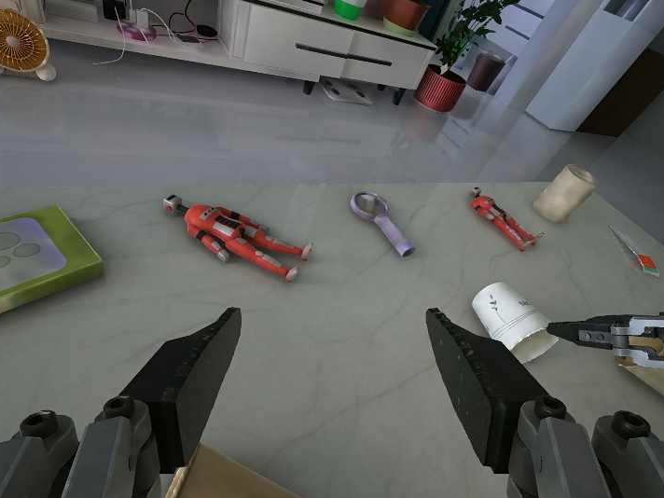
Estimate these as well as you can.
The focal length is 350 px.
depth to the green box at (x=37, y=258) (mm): 310
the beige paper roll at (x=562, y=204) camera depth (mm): 733
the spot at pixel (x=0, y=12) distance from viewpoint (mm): 1137
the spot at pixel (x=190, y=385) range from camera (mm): 84
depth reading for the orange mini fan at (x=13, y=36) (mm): 1171
